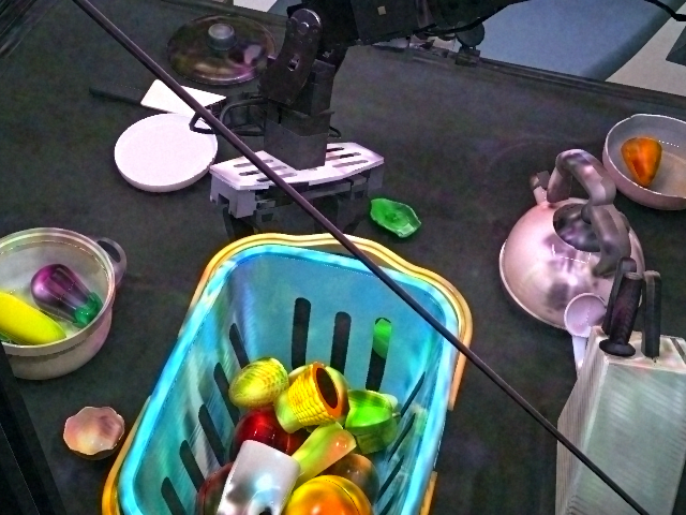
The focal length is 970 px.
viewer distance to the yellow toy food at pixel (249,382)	70.5 centimetres.
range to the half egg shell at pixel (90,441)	73.5 centimetres.
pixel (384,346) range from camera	80.0 centimetres.
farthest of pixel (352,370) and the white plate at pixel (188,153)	The white plate at pixel (188,153).
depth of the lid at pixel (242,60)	102.6 centimetres.
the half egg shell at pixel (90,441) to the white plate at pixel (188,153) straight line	32.1 centimetres.
